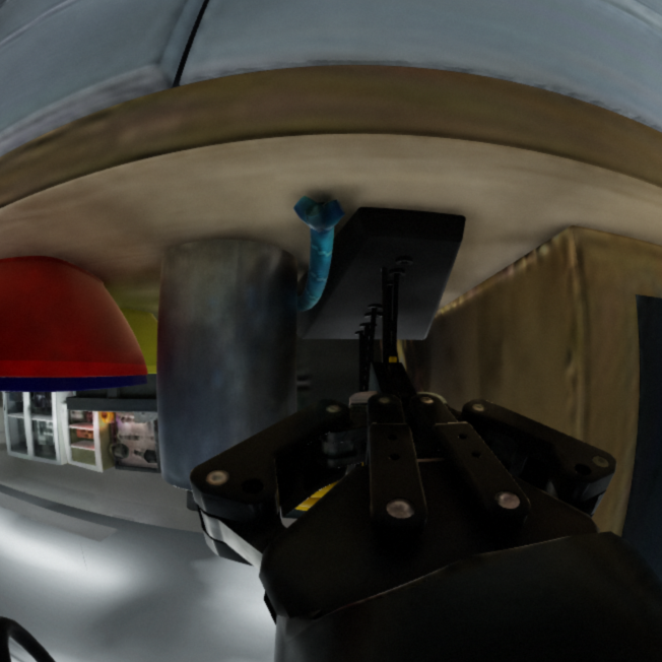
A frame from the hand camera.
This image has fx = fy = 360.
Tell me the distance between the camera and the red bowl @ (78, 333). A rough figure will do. Around 19 cm.
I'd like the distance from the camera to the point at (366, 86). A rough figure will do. Around 11 cm.
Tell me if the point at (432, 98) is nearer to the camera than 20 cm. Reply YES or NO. YES.
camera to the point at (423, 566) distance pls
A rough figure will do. Around 6 cm.
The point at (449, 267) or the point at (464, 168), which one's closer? The point at (464, 168).
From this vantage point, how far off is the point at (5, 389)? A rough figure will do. Around 14 cm.
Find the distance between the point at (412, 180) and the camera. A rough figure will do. Around 14 cm.
